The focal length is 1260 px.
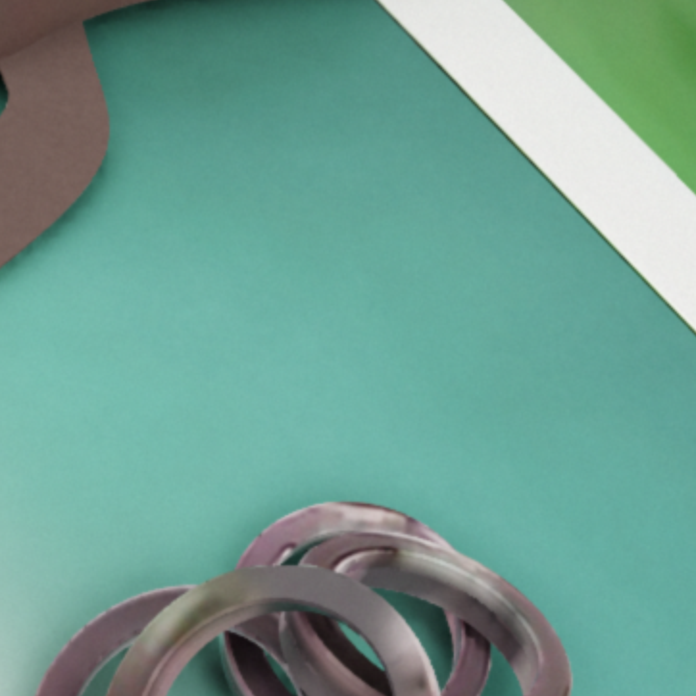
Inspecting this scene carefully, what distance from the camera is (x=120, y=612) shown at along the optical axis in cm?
23.7

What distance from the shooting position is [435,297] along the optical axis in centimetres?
32.4

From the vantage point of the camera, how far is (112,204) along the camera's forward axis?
0.32 metres

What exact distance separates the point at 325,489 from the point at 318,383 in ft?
0.09

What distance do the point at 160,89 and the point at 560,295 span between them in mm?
118

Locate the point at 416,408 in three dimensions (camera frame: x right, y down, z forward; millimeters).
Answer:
(16, 15, 303)

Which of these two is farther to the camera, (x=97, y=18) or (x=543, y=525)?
(x=97, y=18)

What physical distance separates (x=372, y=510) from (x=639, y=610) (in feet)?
0.23

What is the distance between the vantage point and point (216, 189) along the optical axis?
327mm

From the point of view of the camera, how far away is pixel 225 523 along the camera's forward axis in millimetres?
274

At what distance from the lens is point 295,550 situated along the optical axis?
26.4cm

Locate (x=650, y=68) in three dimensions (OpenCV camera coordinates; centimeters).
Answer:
(9.6, -8.9, 40.0)

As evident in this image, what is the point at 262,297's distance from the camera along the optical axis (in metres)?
0.31

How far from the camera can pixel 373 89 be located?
362 mm

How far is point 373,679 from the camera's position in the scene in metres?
0.21

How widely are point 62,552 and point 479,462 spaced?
9.8cm

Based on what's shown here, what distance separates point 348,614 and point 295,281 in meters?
0.13

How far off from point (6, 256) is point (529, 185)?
14.4cm

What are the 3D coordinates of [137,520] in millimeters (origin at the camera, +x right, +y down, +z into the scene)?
(-44, 36, 269)
